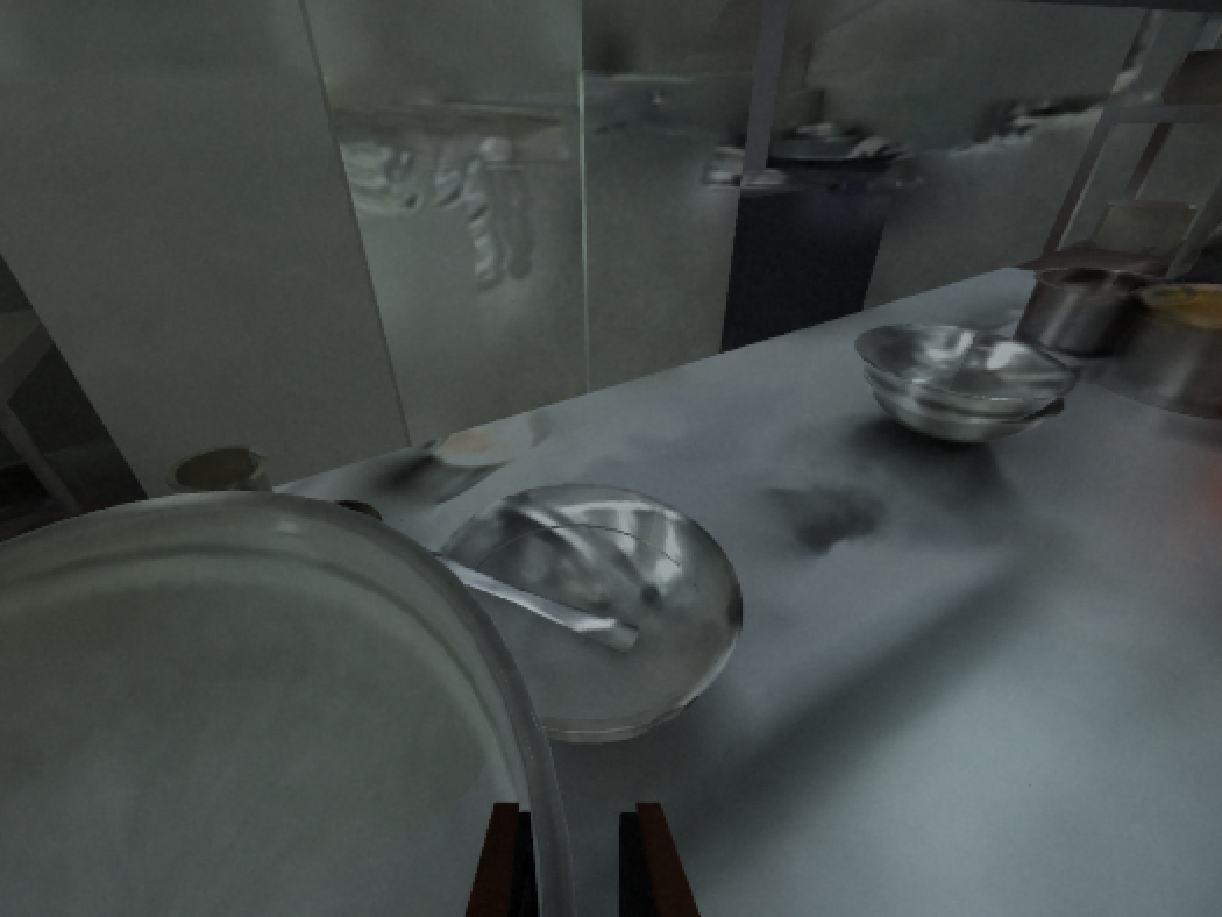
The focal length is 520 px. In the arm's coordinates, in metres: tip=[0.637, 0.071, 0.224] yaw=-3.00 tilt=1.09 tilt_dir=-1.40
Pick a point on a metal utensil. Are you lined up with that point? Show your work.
Metal utensil: at (617, 641)
Going straight down, the gripper lands: below the picture
Gap right in the picture ~ 0.031 m
Gap up in the picture ~ 0.226 m
Picture right, in the arm's axes = (cos(yaw), sin(yaw)) = (cos(-3.00), sin(-3.00)) = (-0.990, -0.141)
Picture up, in the arm's axes = (-sin(yaw), cos(yaw)) = (0.141, -0.990)
Move = gap right * picture right + gap up * picture up = 0.031 * (-0.990, -0.141) + 0.226 * (0.141, -0.990) = (0.001, -0.228) m
New position = tip + move = (0.637, 0.071) + (0.001, -0.228) = (0.638, -0.157) m
Distance to move = sqrt(0.001**2 + (-0.228)**2) = 0.228 m
Lined up (within 0.02 m)? 0.228 >= 0.02, so no
